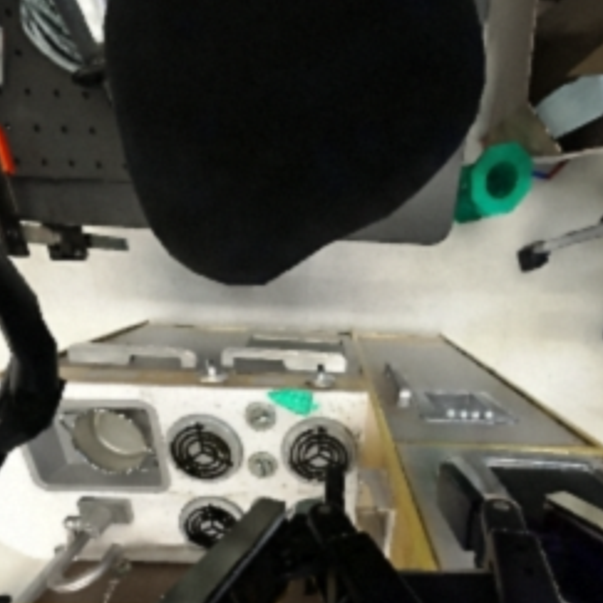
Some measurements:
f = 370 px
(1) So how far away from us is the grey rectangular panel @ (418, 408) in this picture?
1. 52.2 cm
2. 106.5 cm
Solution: 1
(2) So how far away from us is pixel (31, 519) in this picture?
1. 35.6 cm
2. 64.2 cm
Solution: 2
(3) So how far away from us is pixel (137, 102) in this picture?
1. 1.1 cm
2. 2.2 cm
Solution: 2
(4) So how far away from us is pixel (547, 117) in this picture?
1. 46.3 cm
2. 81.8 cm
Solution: 2
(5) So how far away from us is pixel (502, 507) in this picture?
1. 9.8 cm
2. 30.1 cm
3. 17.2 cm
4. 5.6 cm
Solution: 1
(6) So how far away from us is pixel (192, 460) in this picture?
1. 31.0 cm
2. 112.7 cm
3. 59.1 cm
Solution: 3
